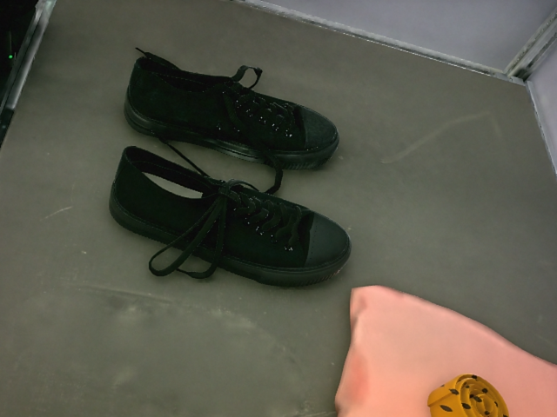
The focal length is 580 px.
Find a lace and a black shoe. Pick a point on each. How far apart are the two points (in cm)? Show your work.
Lace: pixel (227, 101), depth ≈ 63.4 cm
Black shoe: pixel (164, 110), depth ≈ 61.7 cm
Gap in the image plane ≈ 6.6 cm
Depth gap = 63.4 − 61.7 = 1.7 cm
Straight-line distance = √(gap in the image plane² + depth gap²) = √(6.6² + 1.7²) = 6.8 cm
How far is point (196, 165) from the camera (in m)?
0.650
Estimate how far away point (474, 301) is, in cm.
66.8
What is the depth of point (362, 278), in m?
0.636
